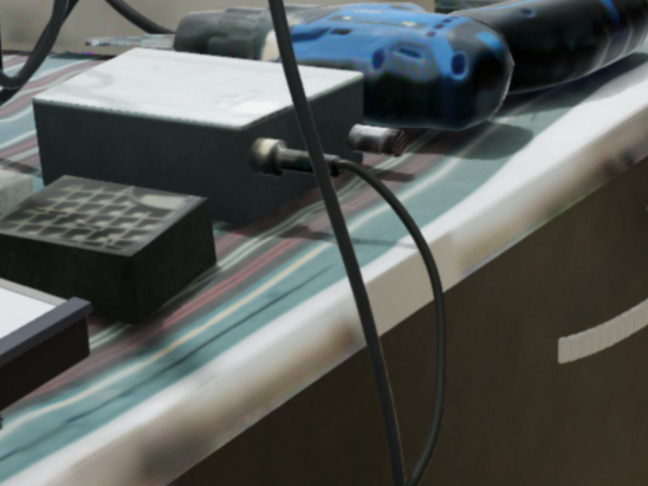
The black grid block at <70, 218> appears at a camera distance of 0.40 meters.
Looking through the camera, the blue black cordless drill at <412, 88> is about 0.52 meters away.
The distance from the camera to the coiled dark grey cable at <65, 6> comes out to 0.49 meters.
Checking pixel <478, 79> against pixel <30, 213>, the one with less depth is pixel <30, 213>.
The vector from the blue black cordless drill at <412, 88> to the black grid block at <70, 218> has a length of 0.17 meters.
